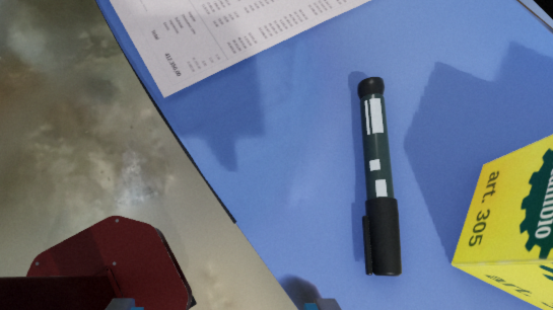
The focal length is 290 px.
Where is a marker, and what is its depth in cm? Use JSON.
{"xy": [387, 219], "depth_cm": 17.0}
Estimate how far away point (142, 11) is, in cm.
22.9
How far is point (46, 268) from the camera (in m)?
1.032
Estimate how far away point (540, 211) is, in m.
0.139
